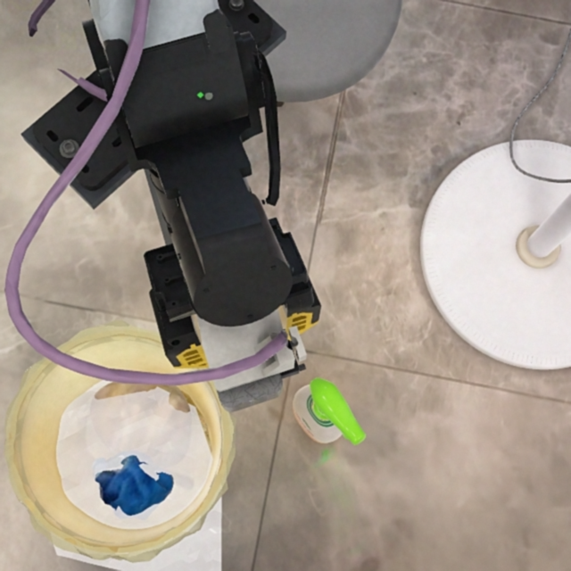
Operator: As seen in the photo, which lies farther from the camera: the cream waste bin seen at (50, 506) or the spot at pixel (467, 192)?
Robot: spot at pixel (467, 192)
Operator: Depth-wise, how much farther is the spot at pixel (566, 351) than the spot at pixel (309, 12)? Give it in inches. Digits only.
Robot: 8
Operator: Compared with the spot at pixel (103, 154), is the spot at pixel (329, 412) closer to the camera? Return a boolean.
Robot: False
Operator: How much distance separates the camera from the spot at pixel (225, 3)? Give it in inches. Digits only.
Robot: 29
